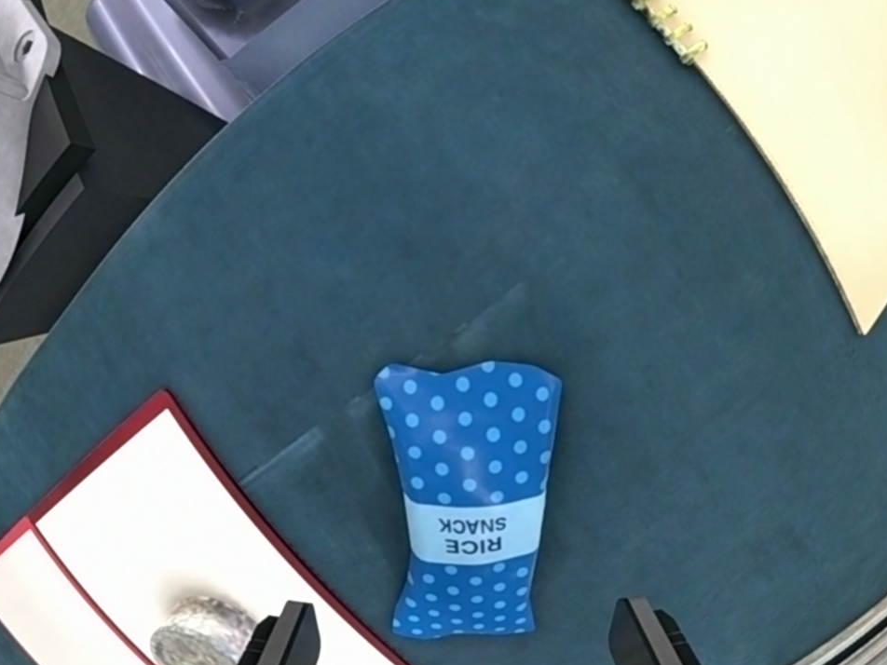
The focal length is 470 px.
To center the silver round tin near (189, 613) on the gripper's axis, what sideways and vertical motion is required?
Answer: left by 12.4 cm; down by 5.6 cm
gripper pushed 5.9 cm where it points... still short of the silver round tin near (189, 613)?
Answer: nope
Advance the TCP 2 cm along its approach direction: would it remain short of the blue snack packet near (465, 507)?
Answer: yep
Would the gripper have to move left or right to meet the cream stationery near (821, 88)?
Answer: right
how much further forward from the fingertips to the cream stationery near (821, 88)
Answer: 5.2 cm
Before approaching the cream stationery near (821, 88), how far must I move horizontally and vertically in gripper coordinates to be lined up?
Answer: right by 16.1 cm; up by 18.2 cm
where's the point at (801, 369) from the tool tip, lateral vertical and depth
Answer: right by 15.0 cm; up by 5.6 cm; forward by 5.6 cm
